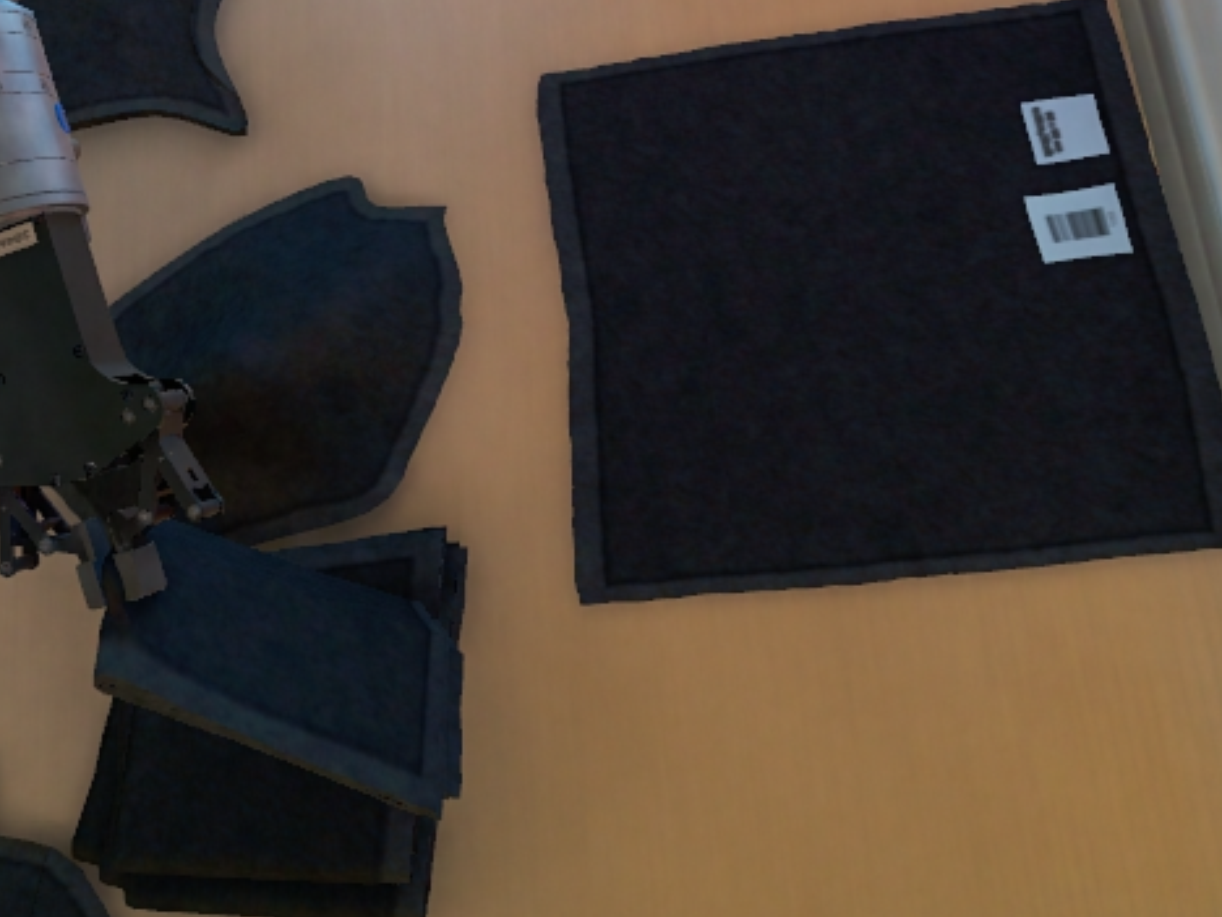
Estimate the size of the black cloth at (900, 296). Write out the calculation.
Real size ≈ 30.9 cm
Endpoints: (569, 329), (1187, 269)
Apparent size = √((1187 − 569)² + (329 − 269)²) = 621 px
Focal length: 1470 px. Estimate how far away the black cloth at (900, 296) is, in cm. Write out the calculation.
Depth = focal length × real size / apparent size = 1470 × 30.9 / 621 = 73.1 cm
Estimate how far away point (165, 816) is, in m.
0.68
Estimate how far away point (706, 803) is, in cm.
68.8
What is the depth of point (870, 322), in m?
0.75
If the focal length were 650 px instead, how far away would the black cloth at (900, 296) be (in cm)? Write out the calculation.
Depth = focal length × real size / apparent size = 650 × 30.9 / 621 = 32.3 cm
